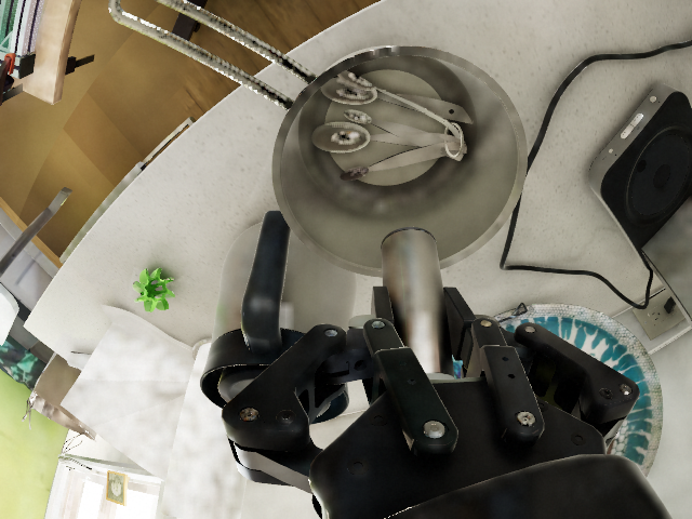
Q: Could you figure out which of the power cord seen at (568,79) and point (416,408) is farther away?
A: the power cord seen at (568,79)
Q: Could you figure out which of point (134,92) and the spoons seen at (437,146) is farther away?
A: point (134,92)
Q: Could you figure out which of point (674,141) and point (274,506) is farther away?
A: point (274,506)
